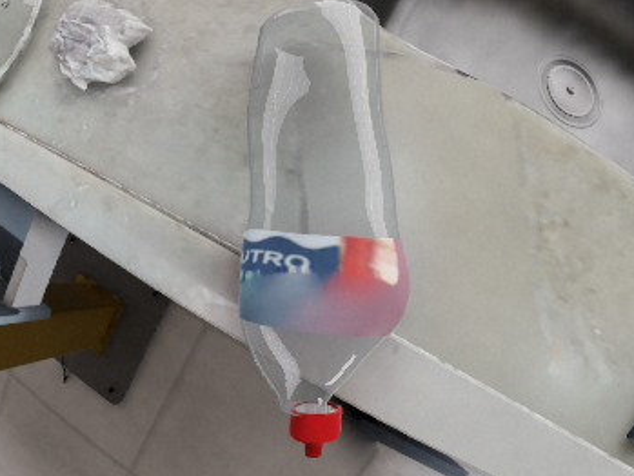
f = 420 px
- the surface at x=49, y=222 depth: 45.0 centimeters
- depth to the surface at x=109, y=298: 114.1 centimeters
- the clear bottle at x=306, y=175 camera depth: 18.3 centimeters
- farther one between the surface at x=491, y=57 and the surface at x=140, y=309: the surface at x=140, y=309
